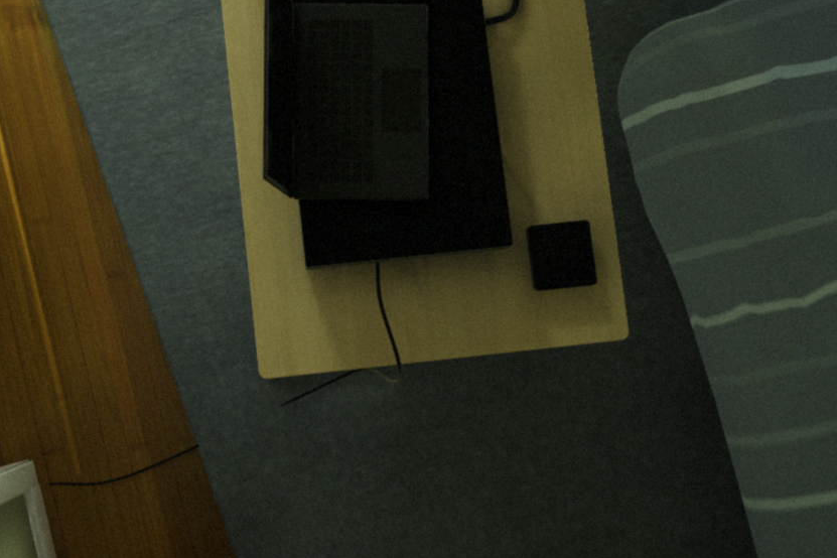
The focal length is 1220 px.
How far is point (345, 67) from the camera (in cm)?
208.0
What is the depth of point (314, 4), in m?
2.092
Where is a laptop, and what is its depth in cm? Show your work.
Pixel: (355, 56)
Endpoints: (345, 199), (347, 4)
Span in the image = √((347 − 345)² + (199 − 4)²) = 195 px
Actual span ≈ 33.8 cm
Depth = focal length × actual span / span in the image = 1220 × 33.8 / 195 = 211.5 cm
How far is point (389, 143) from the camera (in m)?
2.068
